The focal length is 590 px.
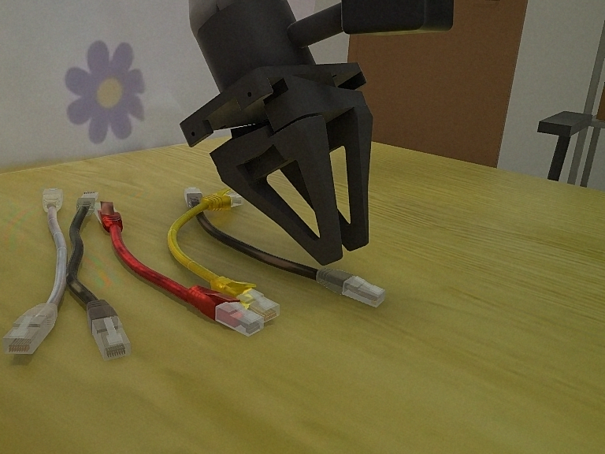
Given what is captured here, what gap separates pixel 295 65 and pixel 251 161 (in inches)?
2.22

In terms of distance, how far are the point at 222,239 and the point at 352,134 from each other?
0.392ft

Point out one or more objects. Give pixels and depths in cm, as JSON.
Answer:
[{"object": "yellow network cable", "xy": [199, 271], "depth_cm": 33.9}, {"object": "light grey network cable", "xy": [50, 216], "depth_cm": 41.0}, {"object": "black network cable", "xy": [81, 295], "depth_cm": 30.7}, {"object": "red network cable", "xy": [126, 258], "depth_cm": 35.3}]

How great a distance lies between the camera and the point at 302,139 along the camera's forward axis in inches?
11.53

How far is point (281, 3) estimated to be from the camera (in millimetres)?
322

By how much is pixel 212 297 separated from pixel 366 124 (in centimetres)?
13.1

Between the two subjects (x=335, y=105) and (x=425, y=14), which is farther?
(x=335, y=105)

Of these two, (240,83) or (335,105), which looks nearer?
(240,83)

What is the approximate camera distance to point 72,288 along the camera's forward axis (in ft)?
1.035

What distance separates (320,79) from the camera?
0.318 metres

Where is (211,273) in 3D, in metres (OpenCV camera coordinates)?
(-0.051, 0.026, 0.334)

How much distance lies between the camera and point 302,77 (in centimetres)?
30.4

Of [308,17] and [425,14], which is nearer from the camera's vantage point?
[425,14]

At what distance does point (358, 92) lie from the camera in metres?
0.344

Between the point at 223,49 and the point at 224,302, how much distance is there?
13.4cm

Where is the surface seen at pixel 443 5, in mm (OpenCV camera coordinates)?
(66, -104, 277)

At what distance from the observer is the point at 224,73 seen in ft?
1.050

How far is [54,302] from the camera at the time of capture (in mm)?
298
